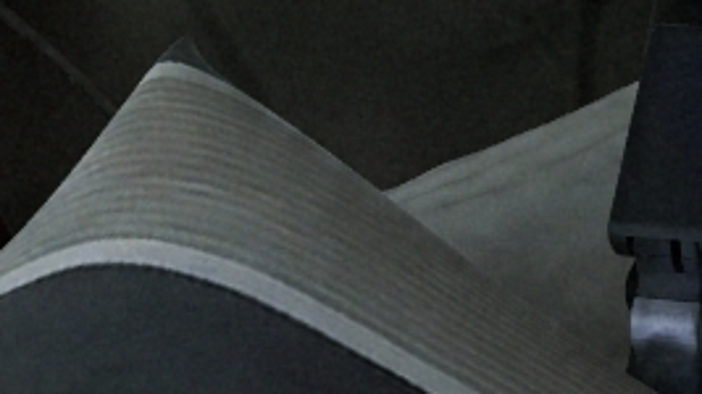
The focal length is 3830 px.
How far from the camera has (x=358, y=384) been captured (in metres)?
0.845

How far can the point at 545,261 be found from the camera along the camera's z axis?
109.2cm

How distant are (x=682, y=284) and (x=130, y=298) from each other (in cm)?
12.8

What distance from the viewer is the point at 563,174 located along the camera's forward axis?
111.8 centimetres

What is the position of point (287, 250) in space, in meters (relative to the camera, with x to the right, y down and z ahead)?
(-0.015, 0.013, 0.897)

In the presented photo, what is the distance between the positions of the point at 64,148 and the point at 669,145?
96.6cm

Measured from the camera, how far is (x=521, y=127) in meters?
1.858

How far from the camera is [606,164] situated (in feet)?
3.675

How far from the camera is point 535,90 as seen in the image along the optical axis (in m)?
1.869

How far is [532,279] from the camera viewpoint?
1.088 m

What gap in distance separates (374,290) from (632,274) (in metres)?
0.063

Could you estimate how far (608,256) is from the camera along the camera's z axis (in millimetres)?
1090

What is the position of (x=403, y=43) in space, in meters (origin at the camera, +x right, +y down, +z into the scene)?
(0.026, -0.075, 1.876)

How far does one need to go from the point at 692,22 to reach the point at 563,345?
0.101 metres

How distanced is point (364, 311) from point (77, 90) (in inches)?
38.85

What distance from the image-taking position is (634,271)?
903 mm

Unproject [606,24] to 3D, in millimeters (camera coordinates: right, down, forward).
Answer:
(126, -85, 1890)
